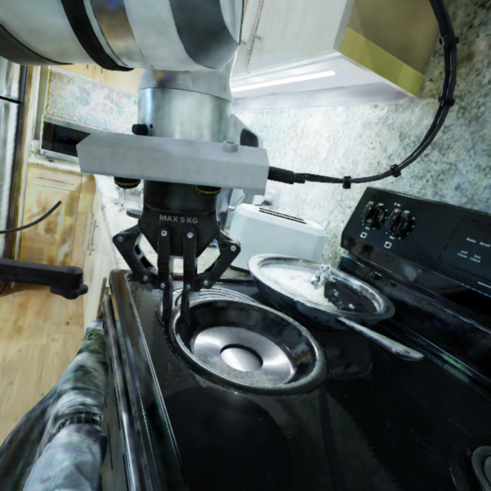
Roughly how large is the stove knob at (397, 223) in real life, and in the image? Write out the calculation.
Real size: about 5.3 cm
Edges: (390, 233), (405, 213)
Size in the image = sqrt((405 - 390)^2 + (233 - 213)^2) = 25 px
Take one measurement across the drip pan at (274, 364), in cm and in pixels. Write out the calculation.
Real size: about 17.9 cm
Edges: (165, 320), (328, 375)
Size in the image = sqrt((328 - 165)^2 + (375 - 320)^2) = 172 px
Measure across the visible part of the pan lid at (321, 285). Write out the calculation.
Real size: about 30.8 cm
Edges: (248, 261), (394, 310)
Size in the image = sqrt((394 - 248)^2 + (310 - 261)^2) = 154 px
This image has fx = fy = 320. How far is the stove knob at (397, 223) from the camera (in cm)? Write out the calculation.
Depth = focal length * real size / size in the image = 320 * 5.3 / 25 = 67.8 cm
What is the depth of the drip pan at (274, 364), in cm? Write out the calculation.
Depth = focal length * real size / size in the image = 320 * 17.9 / 172 = 33.3 cm
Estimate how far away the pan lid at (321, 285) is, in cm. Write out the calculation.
Depth = focal length * real size / size in the image = 320 * 30.8 / 154 = 64.0 cm
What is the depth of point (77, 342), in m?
1.772
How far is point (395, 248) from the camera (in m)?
0.703
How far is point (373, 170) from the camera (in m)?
0.895
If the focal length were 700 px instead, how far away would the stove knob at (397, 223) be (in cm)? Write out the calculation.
Depth = focal length * real size / size in the image = 700 * 5.3 / 25 = 148.4 cm
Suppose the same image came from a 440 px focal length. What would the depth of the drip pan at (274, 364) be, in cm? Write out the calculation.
Depth = focal length * real size / size in the image = 440 * 17.9 / 172 = 45.8 cm
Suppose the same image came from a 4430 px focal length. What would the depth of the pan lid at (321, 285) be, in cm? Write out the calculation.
Depth = focal length * real size / size in the image = 4430 * 30.8 / 154 = 886.0 cm
